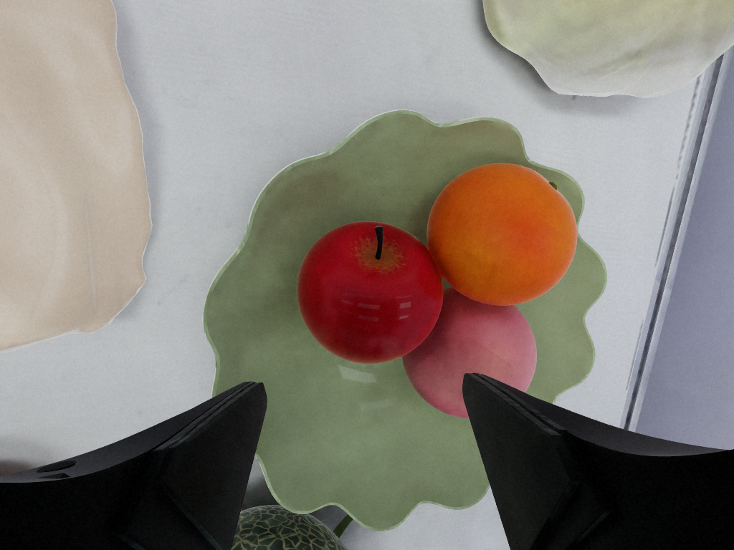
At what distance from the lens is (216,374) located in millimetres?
164

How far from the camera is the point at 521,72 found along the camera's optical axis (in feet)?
0.81

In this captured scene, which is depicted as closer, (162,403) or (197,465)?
(197,465)

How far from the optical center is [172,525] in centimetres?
8.2

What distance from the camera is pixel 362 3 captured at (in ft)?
0.68

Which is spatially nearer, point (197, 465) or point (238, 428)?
point (197, 465)

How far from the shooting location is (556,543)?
0.275ft

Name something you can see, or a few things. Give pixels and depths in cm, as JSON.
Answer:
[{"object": "orange fake fruit", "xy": [492, 233], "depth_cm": 16.0}, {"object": "red fake fruit", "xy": [399, 292], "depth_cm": 16.4}]

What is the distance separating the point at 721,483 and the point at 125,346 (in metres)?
0.24

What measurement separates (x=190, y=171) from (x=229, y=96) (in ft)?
0.15

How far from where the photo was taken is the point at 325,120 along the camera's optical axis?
0.21 m

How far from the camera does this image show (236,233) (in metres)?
0.21

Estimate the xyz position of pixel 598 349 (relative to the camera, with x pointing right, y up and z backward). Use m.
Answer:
(0.209, -0.067, -0.326)

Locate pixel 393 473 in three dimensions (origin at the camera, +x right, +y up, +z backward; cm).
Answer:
(1.7, -12.6, -23.0)

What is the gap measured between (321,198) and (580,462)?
6.20 inches

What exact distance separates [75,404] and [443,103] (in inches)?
11.24

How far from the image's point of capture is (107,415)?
8.37 inches

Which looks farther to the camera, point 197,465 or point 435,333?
point 435,333
